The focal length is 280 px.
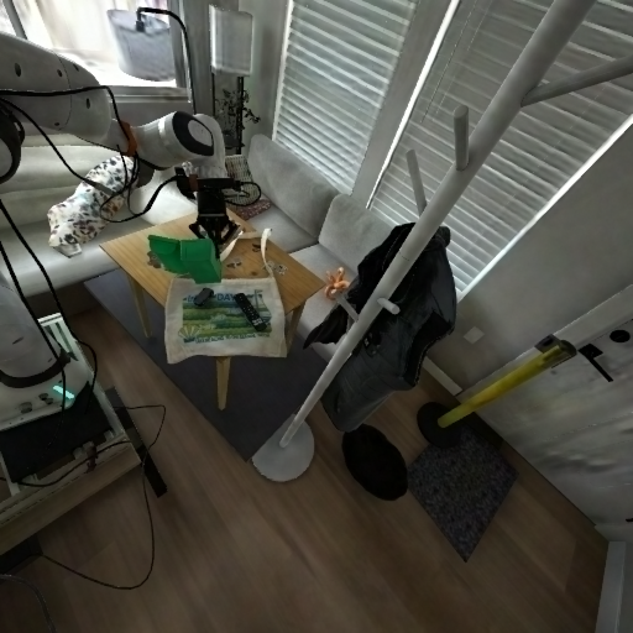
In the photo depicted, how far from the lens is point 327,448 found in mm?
1634

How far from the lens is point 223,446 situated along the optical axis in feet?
4.956

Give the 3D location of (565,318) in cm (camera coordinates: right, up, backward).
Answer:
(121.8, -0.9, -138.6)

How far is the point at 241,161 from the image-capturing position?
202.4 centimetres

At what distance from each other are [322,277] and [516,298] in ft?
3.601

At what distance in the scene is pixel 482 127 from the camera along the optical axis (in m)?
0.391

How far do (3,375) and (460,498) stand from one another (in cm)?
205.0

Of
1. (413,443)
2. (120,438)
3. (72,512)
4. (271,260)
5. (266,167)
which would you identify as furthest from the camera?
(266,167)

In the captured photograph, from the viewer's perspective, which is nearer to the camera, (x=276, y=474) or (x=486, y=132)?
(x=486, y=132)

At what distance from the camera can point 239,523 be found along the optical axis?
4.369 feet

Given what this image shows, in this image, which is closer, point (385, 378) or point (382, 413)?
point (385, 378)

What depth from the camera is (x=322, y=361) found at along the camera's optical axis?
58.50 inches

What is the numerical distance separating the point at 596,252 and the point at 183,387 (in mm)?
1862

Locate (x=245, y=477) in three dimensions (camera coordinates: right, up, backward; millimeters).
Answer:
(-363, -824, -1449)

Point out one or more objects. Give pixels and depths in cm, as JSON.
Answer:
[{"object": "white tote bag", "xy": [182, 340], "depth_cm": 79.9}, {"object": "dark remote", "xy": [245, 305], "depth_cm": 89.7}, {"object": "green box", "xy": [183, 257], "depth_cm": 70.8}, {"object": "coat stand", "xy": [519, 83], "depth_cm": 34.9}]

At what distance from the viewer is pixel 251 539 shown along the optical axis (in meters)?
1.307

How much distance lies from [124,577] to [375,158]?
2.392 meters

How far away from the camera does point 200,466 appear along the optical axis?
4.700ft
